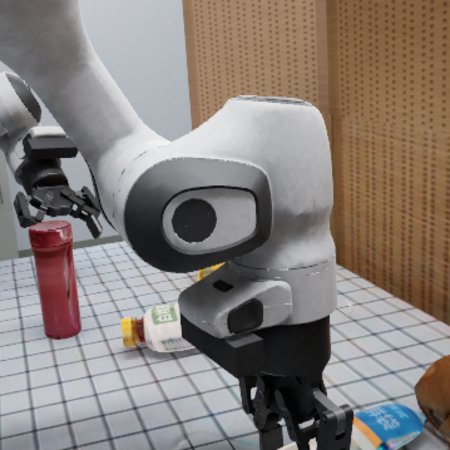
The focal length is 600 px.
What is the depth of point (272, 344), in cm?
48.4
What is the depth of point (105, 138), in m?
0.530
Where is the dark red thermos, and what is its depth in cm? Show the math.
Position in the image: (60, 260)
Opposite edges: (52, 245), (66, 338)
Size in pixels = √((66 - 52)² + (338 - 245)²) = 94 px
Physical size ≈ 14.3 cm
Depth = focal length × physical size / size in pixels = 600 × 14.3 / 94 = 91.3 cm
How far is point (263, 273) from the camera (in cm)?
46.8
